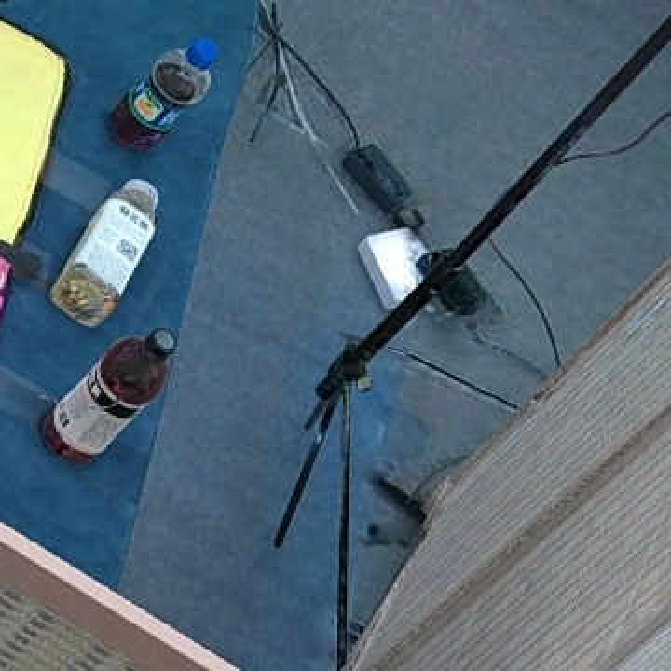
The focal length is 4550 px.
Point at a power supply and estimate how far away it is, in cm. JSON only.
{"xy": [369, 174], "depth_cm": 612.8}
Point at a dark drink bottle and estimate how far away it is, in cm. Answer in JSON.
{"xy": [148, 123], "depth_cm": 477.4}
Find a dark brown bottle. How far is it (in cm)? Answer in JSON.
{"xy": [71, 438], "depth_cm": 448.6}
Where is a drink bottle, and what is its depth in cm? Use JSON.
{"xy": [90, 269], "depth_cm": 459.1}
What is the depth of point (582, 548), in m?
4.940
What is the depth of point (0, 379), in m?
4.528
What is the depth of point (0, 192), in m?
4.667
